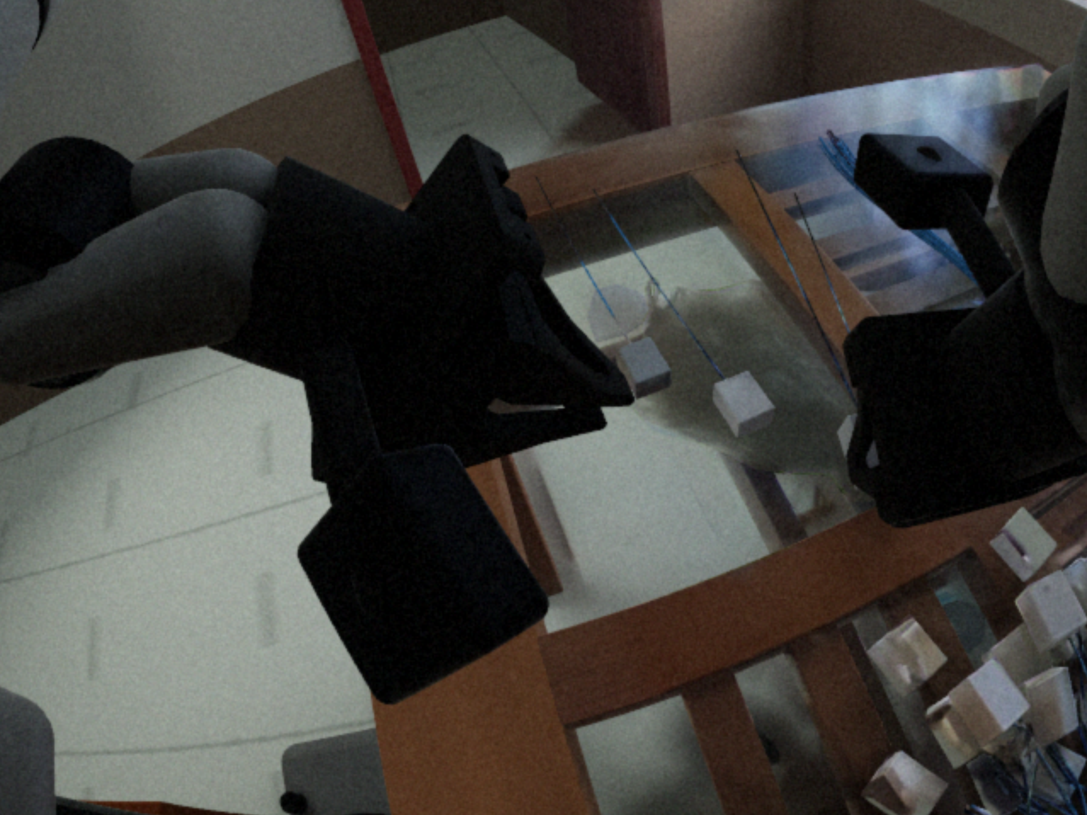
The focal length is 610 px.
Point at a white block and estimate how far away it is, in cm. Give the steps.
Location: (751, 412)
Opposite edges: (727, 379), (759, 428)
Apparent size = sqrt((759 - 727)^2 + (428 - 379)^2) = 59 px
Actual size: about 3.5 cm
Depth = focal length * actual size / apparent size = 610 * 3.5 / 59 = 36.2 cm
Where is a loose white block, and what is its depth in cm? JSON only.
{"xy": [914, 795], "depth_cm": 18.3}
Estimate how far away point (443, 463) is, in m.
0.118
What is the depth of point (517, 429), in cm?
19.7
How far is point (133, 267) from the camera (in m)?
0.116
